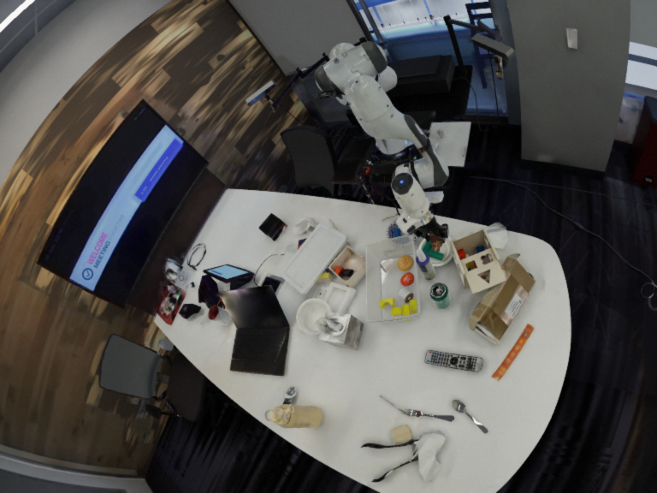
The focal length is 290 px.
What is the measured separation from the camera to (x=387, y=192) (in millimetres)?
2409

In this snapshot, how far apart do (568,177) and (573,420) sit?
5.500 feet

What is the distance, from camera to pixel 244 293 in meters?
1.29

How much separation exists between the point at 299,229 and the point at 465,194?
1.33 m

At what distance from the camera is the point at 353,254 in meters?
1.31

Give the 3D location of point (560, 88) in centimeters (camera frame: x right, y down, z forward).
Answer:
(137.1, -93.2, 113.8)

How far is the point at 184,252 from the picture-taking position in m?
2.04

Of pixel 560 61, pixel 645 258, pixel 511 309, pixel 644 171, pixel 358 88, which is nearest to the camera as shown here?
pixel 358 88

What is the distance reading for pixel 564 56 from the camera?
95.7 centimetres

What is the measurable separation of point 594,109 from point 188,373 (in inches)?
127.82

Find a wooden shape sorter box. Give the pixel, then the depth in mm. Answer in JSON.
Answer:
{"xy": [492, 263], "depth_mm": 855}

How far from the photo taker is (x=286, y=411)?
83.1cm

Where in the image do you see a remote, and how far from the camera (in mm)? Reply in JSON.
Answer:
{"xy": [433, 354], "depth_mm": 912}

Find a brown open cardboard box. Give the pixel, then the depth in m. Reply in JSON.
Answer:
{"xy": [490, 319], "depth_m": 0.799}

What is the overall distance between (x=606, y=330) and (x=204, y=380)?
2.60 meters

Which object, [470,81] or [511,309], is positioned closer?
[511,309]

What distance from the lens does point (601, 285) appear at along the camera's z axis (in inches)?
47.52

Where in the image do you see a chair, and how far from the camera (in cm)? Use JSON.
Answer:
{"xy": [180, 400], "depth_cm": 171.1}

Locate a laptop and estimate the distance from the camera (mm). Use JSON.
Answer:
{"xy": [263, 326], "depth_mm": 1336}

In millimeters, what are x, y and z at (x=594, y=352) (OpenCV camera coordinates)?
(1513, 602, 1077)

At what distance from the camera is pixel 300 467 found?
156.6 cm

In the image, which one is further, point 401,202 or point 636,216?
point 636,216
